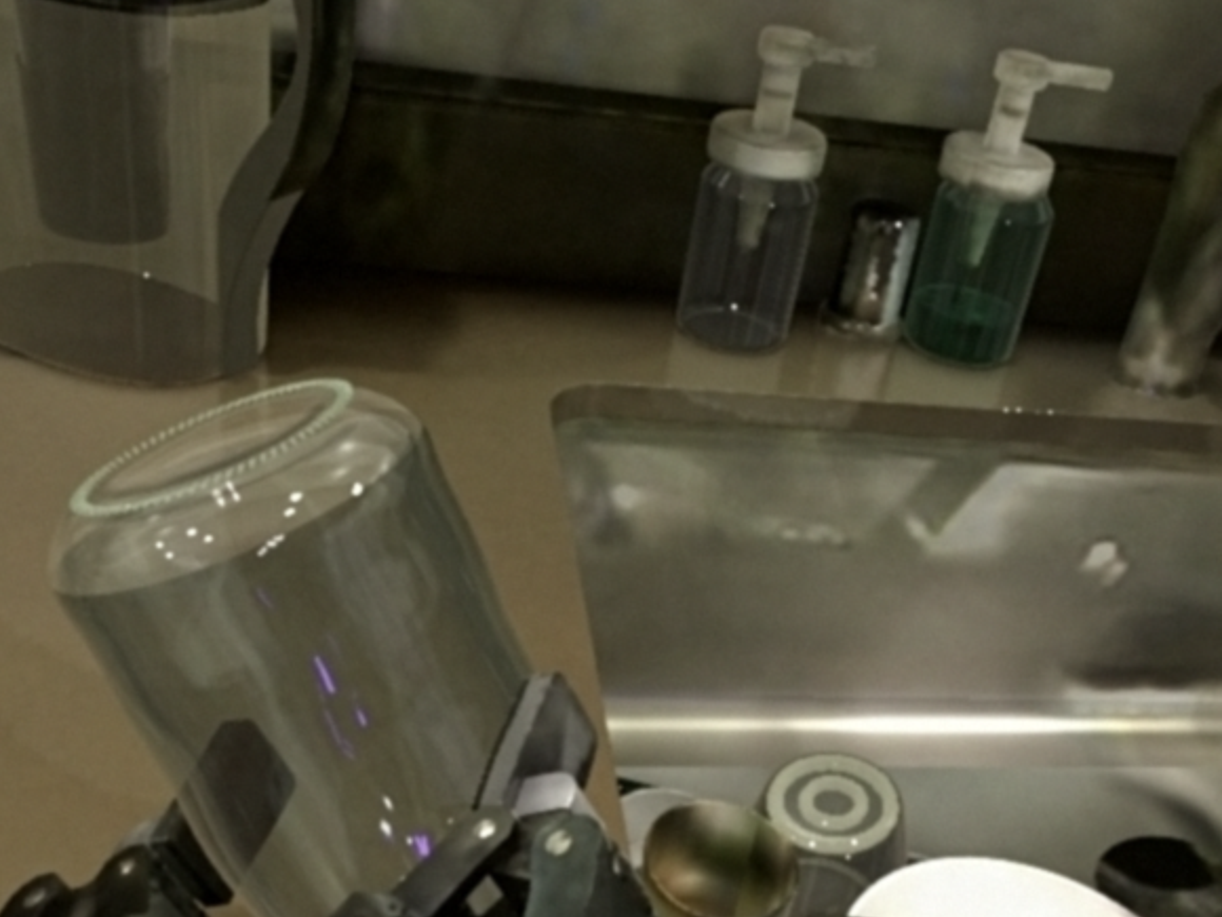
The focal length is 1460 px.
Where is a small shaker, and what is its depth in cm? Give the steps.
Pixel: (852, 294)
Edges: (856, 341), (884, 198)
Size in pixels = √((884 − 856)² + (341 − 198)²) = 146 px
Physical size ≈ 8.0 cm
Distance from the camera = focal length × physical size ÷ size in pixels = 1460 × 8.0 ÷ 146 = 80.0 cm
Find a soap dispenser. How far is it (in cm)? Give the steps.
Pixel: (765, 251)
Edges: (711, 345), (811, 35)
Size in pixels = √((811 − 711)² + (345 − 35)²) = 326 px
Physical size ≈ 16.4 cm
Distance from the camera = focal length × physical size ÷ size in pixels = 1460 × 16.4 ÷ 326 = 73.4 cm
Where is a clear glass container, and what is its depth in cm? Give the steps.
Pixel: (289, 728)
Edges: (141, 739), (479, 539)
Size in pixels = √((479 − 141)² + (739 − 539)²) = 393 px
Physical size ≈ 7.2 cm
Distance from the camera = focal length × physical size ÷ size in pixels = 1460 × 7.2 ÷ 393 = 26.7 cm
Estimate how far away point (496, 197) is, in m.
0.799
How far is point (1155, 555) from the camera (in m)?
0.881
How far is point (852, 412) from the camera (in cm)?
77.9
